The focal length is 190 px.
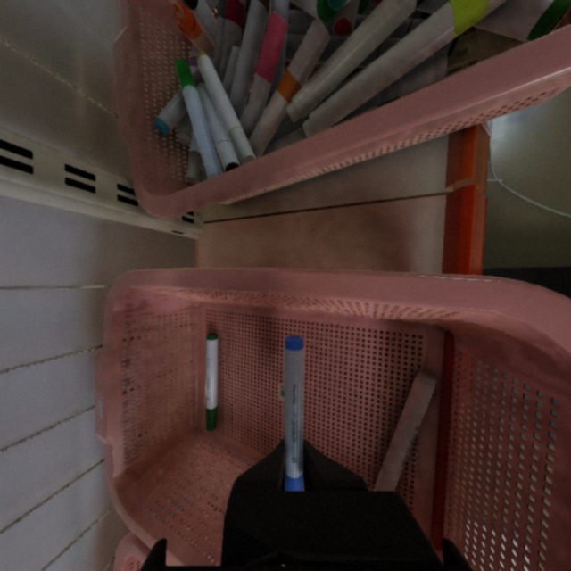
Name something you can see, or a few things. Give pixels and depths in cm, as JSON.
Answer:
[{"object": "white marker", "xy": [290, 437], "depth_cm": 13.3}, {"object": "pink basket", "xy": [526, 333], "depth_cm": 8.6}]

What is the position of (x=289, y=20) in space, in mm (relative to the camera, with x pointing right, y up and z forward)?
(3, 202, 147)

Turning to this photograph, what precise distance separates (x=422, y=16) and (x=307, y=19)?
0.256 feet

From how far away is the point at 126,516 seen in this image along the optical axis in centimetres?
19.9

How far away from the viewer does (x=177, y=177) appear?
206mm

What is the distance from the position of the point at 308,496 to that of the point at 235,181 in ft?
0.553

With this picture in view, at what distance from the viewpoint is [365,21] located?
11.7 cm

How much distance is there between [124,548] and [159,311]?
0.854 feet

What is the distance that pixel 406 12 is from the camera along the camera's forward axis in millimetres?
114

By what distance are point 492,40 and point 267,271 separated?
203 mm

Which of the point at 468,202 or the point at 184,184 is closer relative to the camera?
the point at 468,202

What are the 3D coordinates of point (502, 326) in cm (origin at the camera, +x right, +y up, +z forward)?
(10.7, -2.0, 9.5)

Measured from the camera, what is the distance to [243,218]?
0.801ft

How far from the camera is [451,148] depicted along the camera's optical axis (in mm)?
155

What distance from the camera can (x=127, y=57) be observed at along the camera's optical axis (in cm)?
17.8

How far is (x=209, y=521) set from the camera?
0.190 m

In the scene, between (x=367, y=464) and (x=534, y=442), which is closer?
(x=534, y=442)
